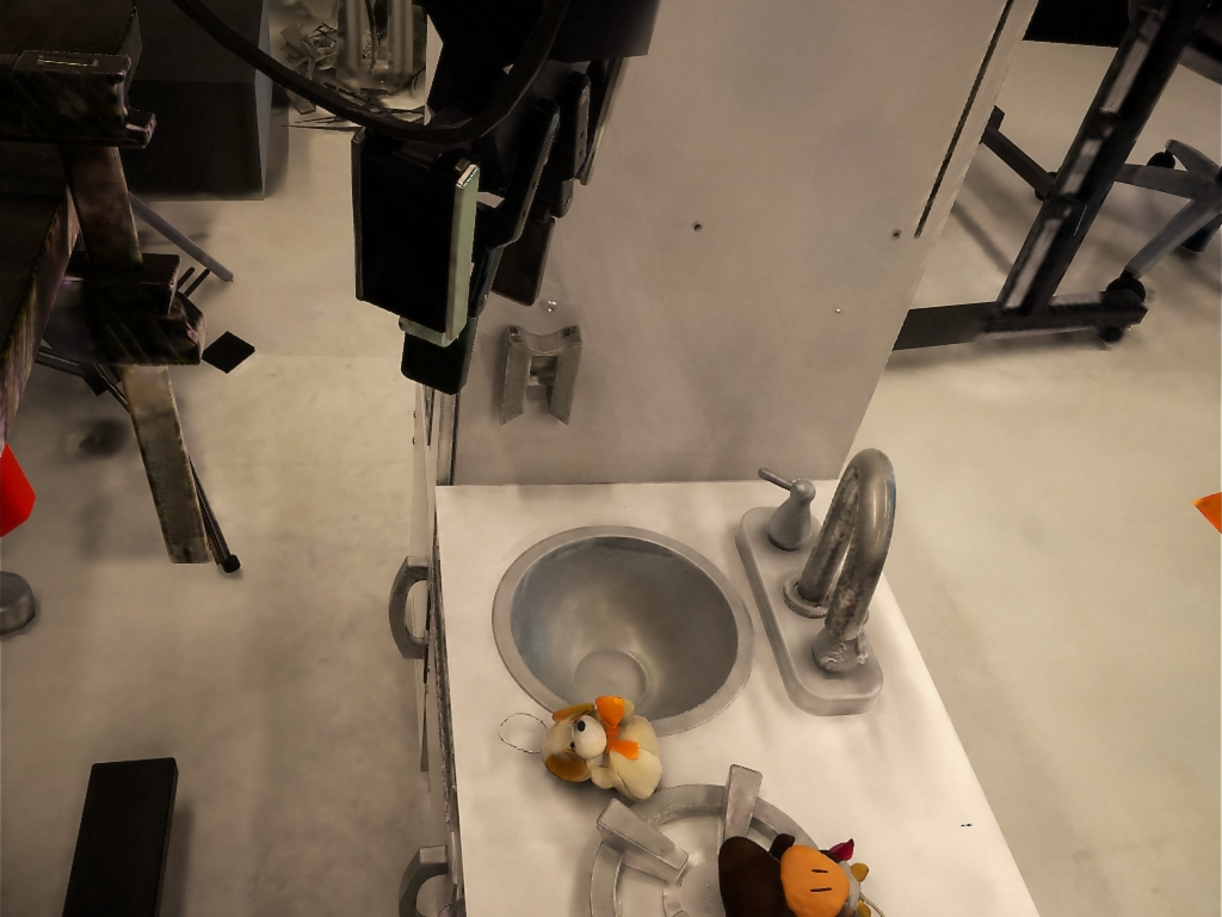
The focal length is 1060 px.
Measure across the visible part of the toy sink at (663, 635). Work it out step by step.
Actual size: about 16.7 cm
Edges: (494, 597), (755, 656)
Apparent size = sqrt((755 - 494)^2 + (656 - 597)^2) = 268 px
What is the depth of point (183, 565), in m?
1.18
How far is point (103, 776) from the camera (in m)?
0.92
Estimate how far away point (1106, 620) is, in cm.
133.2
